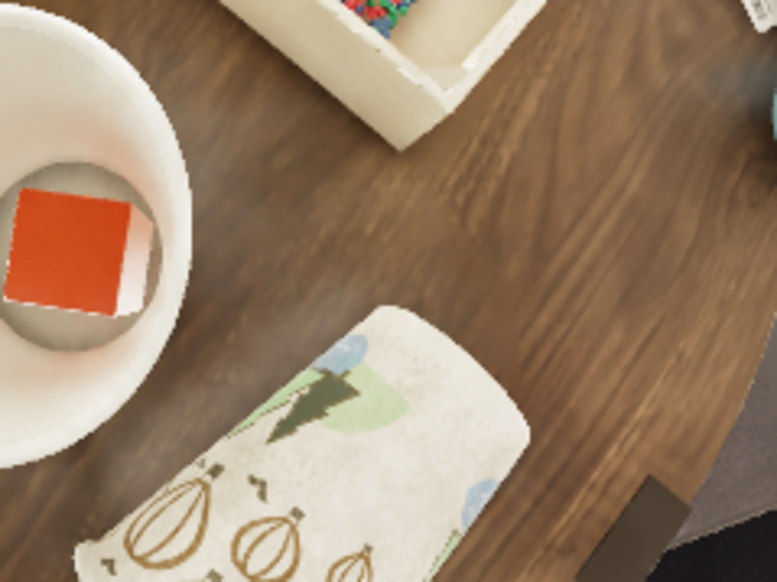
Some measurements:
Please determine how far apart the wooden box seen at 466,21 and the red block seen at 112,268 are. Answer: 6.0 inches
From this photo, how wide is the red block seen at 112,268? Answer: 1.1 inches
Which one is closer up, the red block seen at 112,268 or the wooden box seen at 466,21? Answer: the red block
